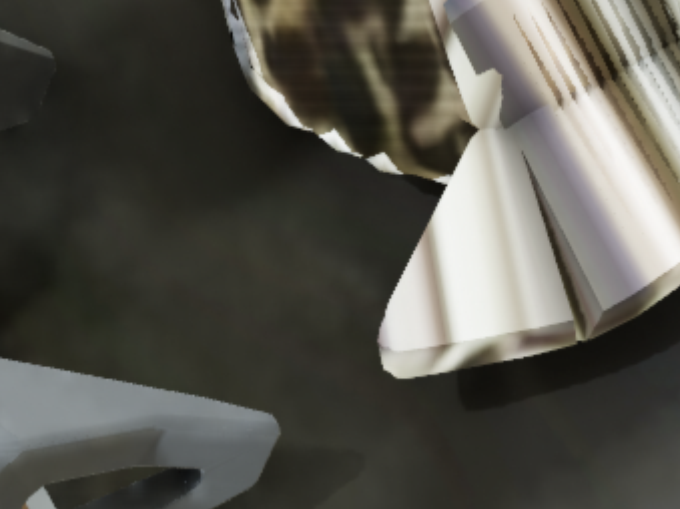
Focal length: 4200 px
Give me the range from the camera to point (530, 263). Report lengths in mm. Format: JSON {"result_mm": 700}
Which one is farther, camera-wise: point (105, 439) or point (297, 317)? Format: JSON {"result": "point (297, 317)"}
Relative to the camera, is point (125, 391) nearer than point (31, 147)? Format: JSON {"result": true}
